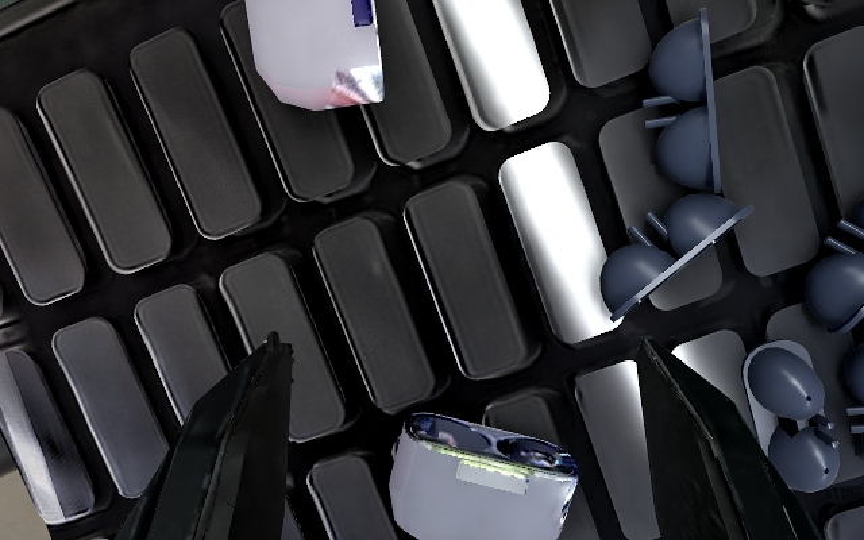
(1) Which is closer to the end-of-arm tool, point (447, 301) or the slate blue double cup at (806, 456)? Answer in a sentence.
Solution: Of point (447, 301) and the slate blue double cup at (806, 456), the one the claw is nearest to is point (447, 301).
(2) How far ahead of the fingertips is point (142, 57), measured along the gripper's pointing direction? Answer in a sentence.
Solution: The fingertips would come level with point (142, 57) after a forward move of 97mm.
(3) Where does point (795, 127) sit laterally compared with the fingertips? Answer in a sentence.
Solution: Taken left-right from the claw, point (795, 127) is located 107mm to the right.
(4) Do you need to move left to be aligned with point (142, 57)?
Solution: Yes.
